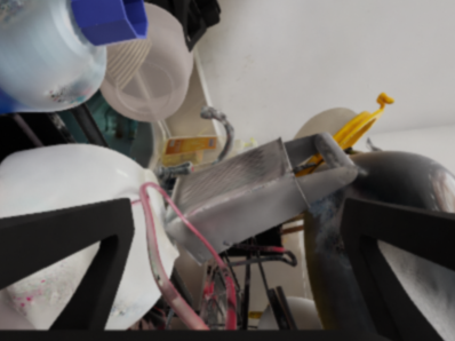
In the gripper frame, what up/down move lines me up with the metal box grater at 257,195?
down: 5.1 centimetres
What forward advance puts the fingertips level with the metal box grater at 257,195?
around 11.9 centimetres
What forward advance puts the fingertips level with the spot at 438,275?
around 5.1 centimetres
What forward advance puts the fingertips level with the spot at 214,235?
around 12.4 centimetres
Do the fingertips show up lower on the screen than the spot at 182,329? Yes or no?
no
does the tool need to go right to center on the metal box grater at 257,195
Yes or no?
yes
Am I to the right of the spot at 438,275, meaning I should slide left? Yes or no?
no
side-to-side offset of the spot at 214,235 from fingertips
left: 1.5 centimetres
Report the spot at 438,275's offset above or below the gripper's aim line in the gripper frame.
down: 7.4 centimetres
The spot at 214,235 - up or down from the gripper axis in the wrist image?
down
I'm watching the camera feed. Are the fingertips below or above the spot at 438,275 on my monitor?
above
